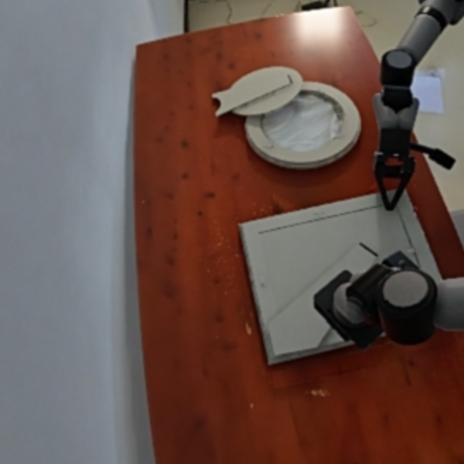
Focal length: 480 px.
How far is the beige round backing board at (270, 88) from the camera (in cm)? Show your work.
True span ≈ 18.4 cm
Opposite edges: (220, 105), (301, 79)
Apparent span = sqrt((301 - 220)^2 + (105 - 79)^2) = 85 px
Distance = focal length * true span / apparent span = 480 * 18.4 / 85 = 103.9 cm
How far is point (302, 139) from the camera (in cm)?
95.7
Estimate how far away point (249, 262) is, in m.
0.82
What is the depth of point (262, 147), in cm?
93.5
